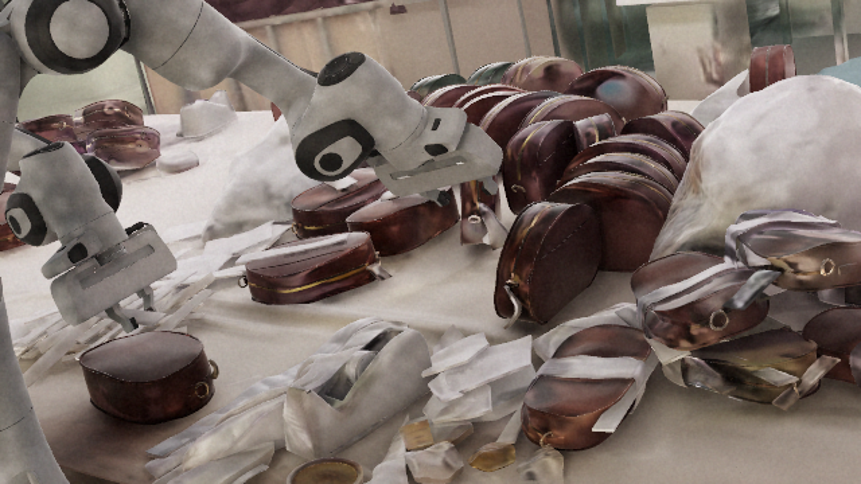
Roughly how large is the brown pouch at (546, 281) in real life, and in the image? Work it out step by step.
True span ≈ 19.0 cm
Opposite edges: (543, 325), (554, 203)
Apparent span = √((554 − 543)² + (325 − 203)²) = 122 px
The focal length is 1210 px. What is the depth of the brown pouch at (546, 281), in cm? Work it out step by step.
Distance = focal length × true span ÷ apparent span = 1210 × 19.0 ÷ 122 = 188.4 cm
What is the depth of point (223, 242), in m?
2.490
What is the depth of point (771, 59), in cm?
247.3
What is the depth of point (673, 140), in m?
2.155
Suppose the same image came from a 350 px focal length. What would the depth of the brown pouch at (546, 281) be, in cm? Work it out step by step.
Distance = focal length × true span ÷ apparent span = 350 × 19.0 ÷ 122 = 54.5 cm
